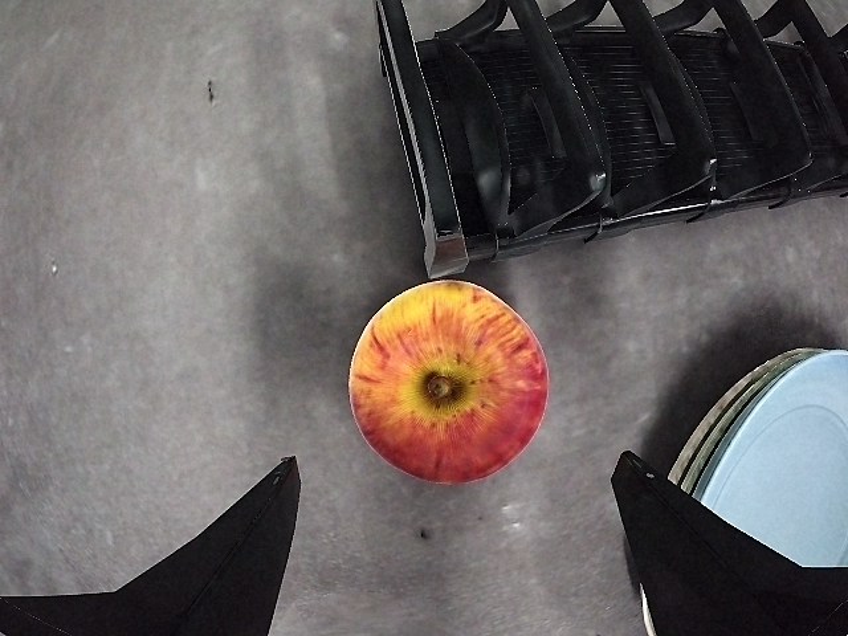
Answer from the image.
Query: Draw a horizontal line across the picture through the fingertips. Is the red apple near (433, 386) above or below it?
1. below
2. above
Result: 2
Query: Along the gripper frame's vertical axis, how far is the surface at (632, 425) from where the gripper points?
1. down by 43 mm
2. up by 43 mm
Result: 1
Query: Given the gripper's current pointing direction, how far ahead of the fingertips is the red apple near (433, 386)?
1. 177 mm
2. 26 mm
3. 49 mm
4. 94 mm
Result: 2
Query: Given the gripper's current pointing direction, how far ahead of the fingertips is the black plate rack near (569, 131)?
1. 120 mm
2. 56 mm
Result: 2
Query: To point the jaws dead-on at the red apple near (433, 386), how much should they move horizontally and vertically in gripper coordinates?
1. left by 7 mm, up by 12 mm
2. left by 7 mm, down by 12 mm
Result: 1
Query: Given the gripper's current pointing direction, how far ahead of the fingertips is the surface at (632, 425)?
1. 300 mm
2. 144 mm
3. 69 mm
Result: 3
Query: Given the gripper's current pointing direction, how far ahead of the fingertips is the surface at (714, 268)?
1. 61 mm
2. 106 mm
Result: 2
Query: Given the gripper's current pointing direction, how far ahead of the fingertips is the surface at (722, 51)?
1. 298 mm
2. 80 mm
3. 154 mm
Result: 3
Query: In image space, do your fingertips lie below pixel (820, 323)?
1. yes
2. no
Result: 1
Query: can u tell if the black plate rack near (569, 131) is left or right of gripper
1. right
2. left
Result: 1
